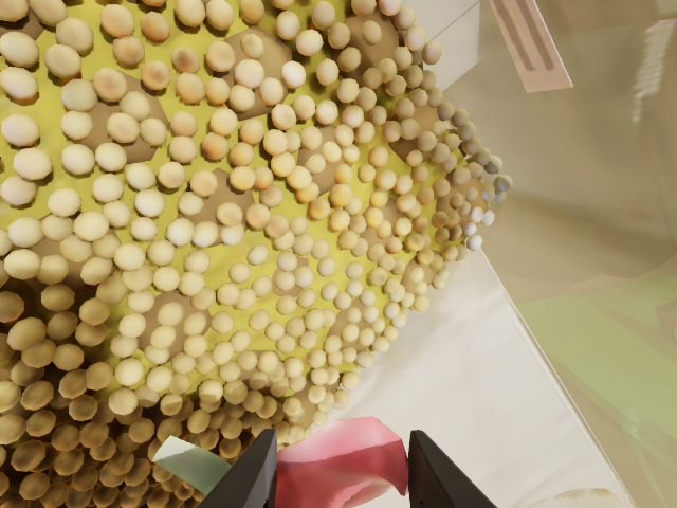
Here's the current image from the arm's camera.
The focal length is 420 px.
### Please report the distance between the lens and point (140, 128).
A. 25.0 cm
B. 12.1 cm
B

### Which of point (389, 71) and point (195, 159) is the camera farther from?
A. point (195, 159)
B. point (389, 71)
B

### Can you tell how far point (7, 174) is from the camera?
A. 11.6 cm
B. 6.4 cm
A

